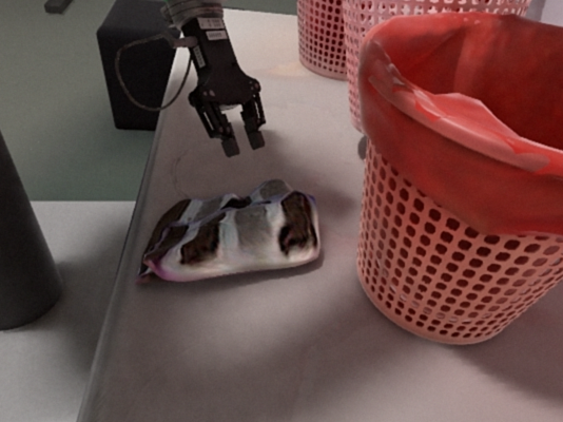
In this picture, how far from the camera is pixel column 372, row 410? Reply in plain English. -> 38.2 cm or so.
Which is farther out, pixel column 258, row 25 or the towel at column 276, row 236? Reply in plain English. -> It would be pixel column 258, row 25.
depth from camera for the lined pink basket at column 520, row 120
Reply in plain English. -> Roughly 47.0 cm from the viewpoint.
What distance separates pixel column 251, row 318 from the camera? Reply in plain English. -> Maybe 45.2 cm.
